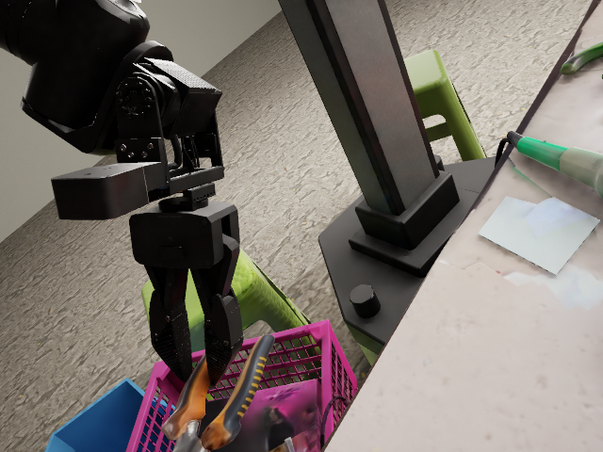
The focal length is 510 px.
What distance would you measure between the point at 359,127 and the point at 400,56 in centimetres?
15.3

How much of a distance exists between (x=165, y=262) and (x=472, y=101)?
1898 mm

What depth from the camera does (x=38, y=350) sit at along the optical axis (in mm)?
2012

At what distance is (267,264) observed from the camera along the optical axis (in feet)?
5.967

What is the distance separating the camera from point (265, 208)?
2.108 metres

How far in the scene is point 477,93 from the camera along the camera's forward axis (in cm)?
209.6

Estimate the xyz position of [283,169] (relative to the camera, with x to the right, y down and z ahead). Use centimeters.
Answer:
(-8.3, -25.7, 230.0)

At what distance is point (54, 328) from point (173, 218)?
194.2 cm

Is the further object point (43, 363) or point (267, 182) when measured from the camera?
point (267, 182)

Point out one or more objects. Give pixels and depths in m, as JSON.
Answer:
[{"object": "soldering iron", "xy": [578, 163], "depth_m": 0.357}, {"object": "dark cable", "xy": [322, 426], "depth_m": 0.441}, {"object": "pale note paper", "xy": [527, 231], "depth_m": 0.357}, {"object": "pink plastic basket", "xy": [342, 376], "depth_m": 0.671}]

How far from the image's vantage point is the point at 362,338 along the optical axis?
1.040 meters

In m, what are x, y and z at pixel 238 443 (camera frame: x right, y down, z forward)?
(-0.085, 0.296, 0.692)

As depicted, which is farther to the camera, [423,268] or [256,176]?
[256,176]

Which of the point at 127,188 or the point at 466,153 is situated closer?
the point at 127,188

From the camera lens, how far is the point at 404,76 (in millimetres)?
960

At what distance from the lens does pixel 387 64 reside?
923 millimetres

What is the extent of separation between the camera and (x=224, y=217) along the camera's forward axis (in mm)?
451

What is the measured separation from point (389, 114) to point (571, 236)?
25.89 inches
